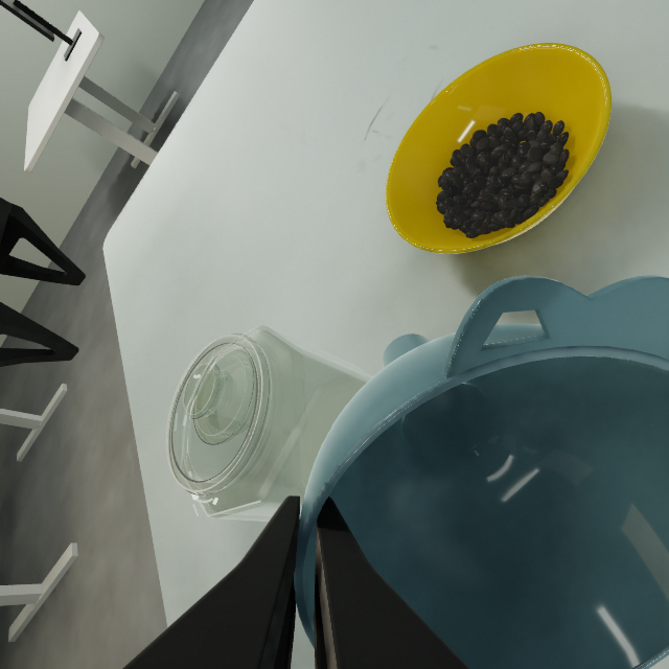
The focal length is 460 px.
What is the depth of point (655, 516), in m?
0.123
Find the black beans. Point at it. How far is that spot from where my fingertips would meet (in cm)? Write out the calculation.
Where the fingertips would meet: at (308, 517), depth ~ 10.9 cm
Black beans: at (498, 181), depth ~ 32.3 cm
Forward = object depth - fingertip depth = 32.3 - 10.9 = 21.4 cm
Right of the fingertips ~ 12.1 cm
Down from the fingertips ~ -15.1 cm
Straight-line distance = sqrt(forward**2 + right**2 + down**2) = sqrt(21.4**2 + 12.1**2 + (-15.1)**2) = 28.9 cm
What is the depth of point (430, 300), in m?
0.350
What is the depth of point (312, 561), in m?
0.111
